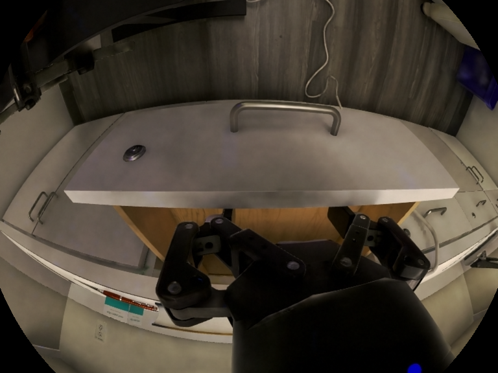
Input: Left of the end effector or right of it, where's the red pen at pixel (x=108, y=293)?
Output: Going by the photo, left.
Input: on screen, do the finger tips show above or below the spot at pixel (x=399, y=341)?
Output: In the photo, the finger tips are above the spot at pixel (x=399, y=341).
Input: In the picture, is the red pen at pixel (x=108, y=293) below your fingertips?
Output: Yes.
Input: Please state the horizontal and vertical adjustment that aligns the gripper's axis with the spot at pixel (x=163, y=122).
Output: Aligning the claw with the spot at pixel (x=163, y=122) in the gripper's frame takes 13.1 cm to the left and 7.5 cm up.
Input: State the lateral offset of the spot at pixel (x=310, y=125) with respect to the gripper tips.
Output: 3.6 cm to the right to line up with the spot at pixel (x=310, y=125).
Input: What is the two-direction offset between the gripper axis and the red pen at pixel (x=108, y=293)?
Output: Aligning the claw with the red pen at pixel (x=108, y=293) in the gripper's frame takes 31.8 cm to the left and 22.3 cm down.
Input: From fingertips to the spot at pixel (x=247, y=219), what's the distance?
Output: I'd put it at 16.8 cm.
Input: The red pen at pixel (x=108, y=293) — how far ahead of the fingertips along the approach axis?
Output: Roughly 0.5 cm.
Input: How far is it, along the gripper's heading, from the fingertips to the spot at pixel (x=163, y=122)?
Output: 5.4 cm from the fingertips.
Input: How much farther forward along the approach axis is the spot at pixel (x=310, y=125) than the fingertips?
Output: Still 3.9 cm.
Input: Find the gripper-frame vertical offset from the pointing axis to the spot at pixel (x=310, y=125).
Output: The TCP, moving up or down in the gripper's own frame to center on the spot at pixel (x=310, y=125), needs to go 6.9 cm up.
